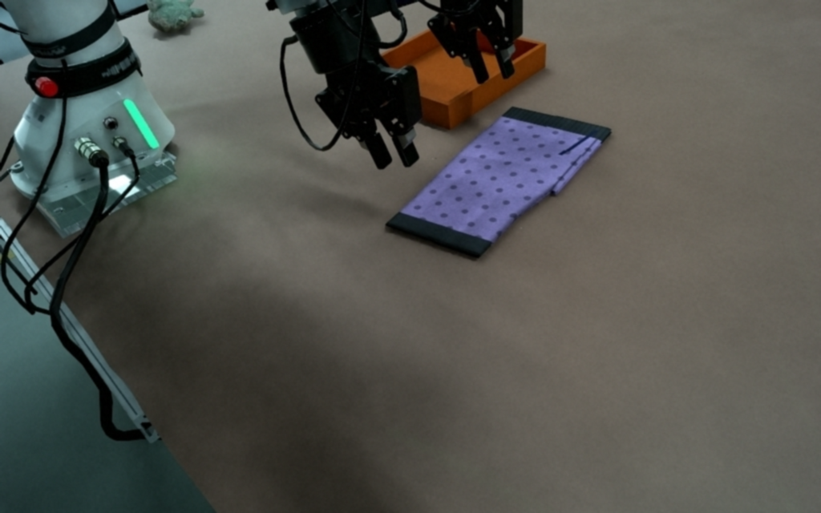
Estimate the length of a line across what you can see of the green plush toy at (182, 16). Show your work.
Actual size ≈ 11.2 cm
Edges: (148, 16), (202, 16)
Size in pixels = 202 - 148 = 54 px
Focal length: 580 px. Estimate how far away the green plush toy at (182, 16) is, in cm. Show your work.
Depth = focal length · actual size / size in pixels = 580 · 11.2 / 54 = 120.3 cm
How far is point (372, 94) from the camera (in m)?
0.59
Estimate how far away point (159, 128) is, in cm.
82.0
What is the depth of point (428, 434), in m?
0.47
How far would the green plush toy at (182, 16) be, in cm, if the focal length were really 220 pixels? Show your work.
Depth = focal length · actual size / size in pixels = 220 · 11.2 / 54 = 45.6 cm
